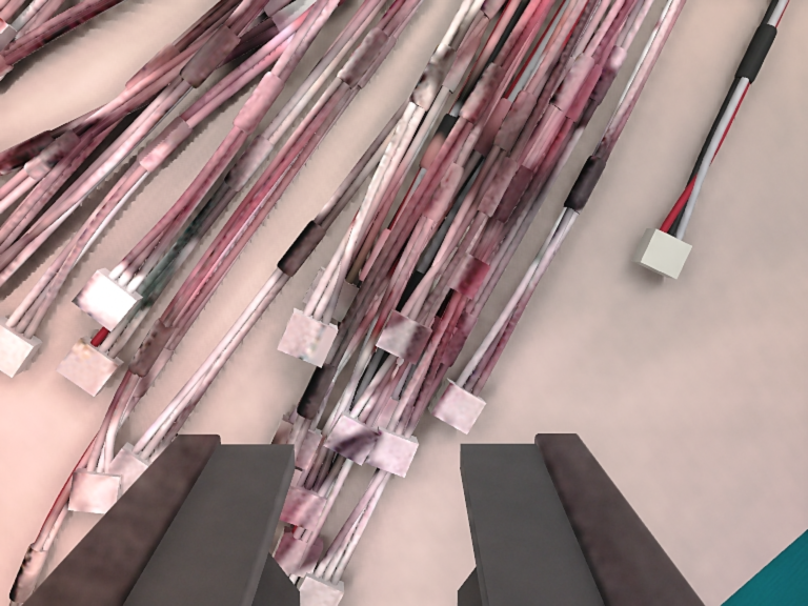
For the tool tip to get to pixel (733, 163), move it 5.8 cm to the right, 3.4 cm up and 6.0 cm forward.
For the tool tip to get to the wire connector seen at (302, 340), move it 1.2 cm to the left, 1.0 cm up and 3.6 cm forward.
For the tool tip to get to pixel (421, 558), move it 0.6 cm to the right, 3.2 cm down and 4.7 cm forward.
